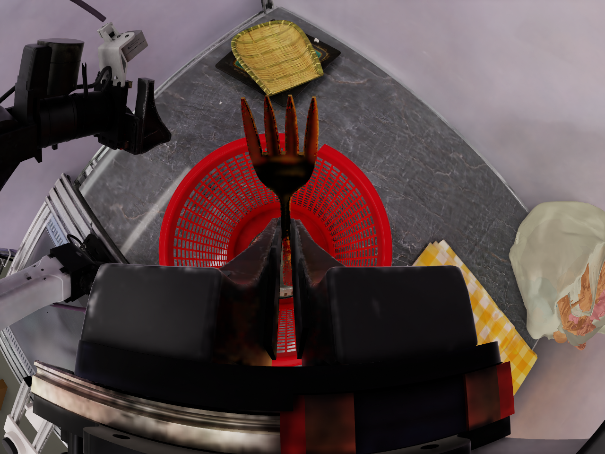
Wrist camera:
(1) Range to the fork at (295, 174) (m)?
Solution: 0.108 meters.
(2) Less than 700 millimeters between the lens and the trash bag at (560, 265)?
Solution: Yes
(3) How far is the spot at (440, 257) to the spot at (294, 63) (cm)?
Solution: Approximately 51.6 centimeters.
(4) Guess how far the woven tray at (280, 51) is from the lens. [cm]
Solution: Its depth is about 54.6 centimeters.
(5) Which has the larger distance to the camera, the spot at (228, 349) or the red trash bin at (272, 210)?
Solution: The red trash bin at (272, 210).
